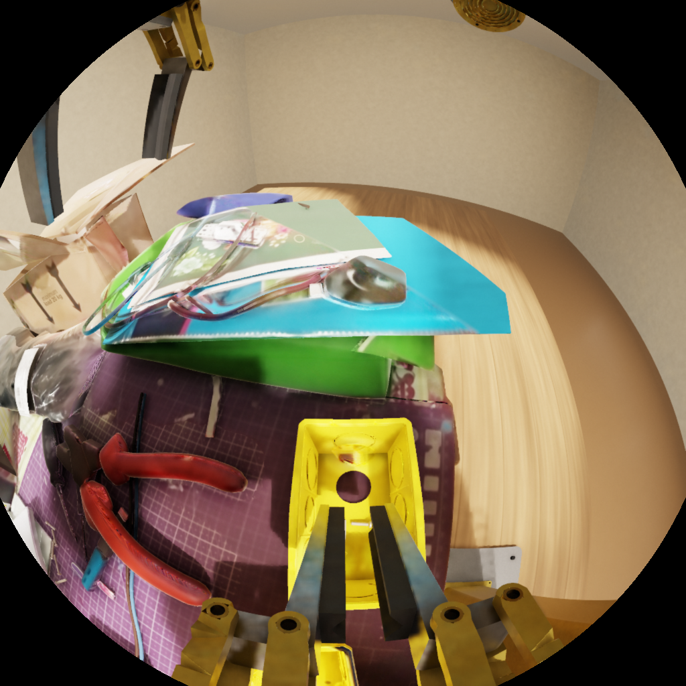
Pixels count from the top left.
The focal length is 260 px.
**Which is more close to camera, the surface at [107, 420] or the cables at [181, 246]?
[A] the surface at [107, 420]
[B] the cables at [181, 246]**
A

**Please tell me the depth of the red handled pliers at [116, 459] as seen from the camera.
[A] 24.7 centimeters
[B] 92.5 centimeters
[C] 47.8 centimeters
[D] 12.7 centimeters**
D

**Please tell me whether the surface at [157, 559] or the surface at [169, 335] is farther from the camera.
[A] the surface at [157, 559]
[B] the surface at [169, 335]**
B

